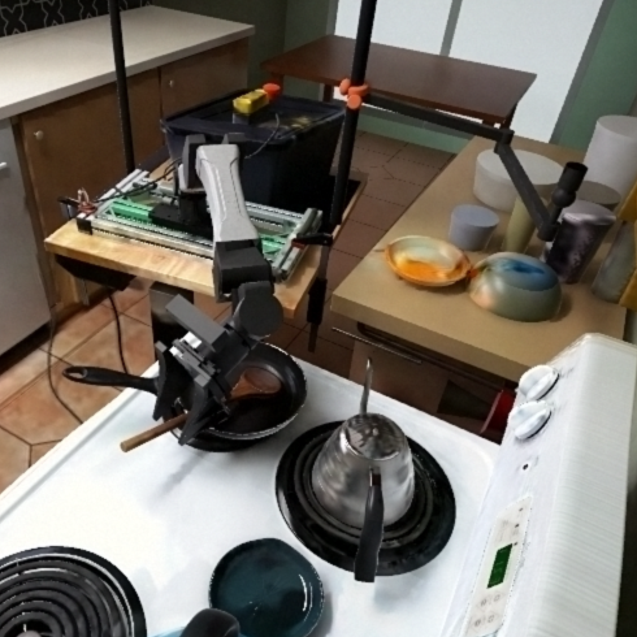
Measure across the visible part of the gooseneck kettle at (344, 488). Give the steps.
Real size ≈ 12.7 cm
Edge pixels: (312, 473), (402, 516)
Size in the image = √((402 − 312)² + (516 − 473)²) = 100 px
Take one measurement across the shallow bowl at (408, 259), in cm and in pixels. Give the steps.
Real size ≈ 18.0 cm
Edge pixels: (387, 260), (468, 260)
Size in the image = 468 − 387 = 81 px
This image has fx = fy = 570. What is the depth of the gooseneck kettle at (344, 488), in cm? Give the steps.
Depth = focal length × real size / size in the image = 570 × 12.7 / 100 = 72.4 cm
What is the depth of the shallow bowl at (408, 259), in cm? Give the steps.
Depth = focal length × real size / size in the image = 570 × 18.0 / 81 = 126.7 cm
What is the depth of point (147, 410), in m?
0.876
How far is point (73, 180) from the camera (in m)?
2.104
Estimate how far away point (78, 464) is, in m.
0.792
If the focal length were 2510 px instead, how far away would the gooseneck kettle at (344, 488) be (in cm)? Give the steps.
Depth = focal length × real size / size in the image = 2510 × 12.7 / 100 = 318.8 cm
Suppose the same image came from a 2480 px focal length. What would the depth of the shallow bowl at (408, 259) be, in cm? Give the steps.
Depth = focal length × real size / size in the image = 2480 × 18.0 / 81 = 551.1 cm
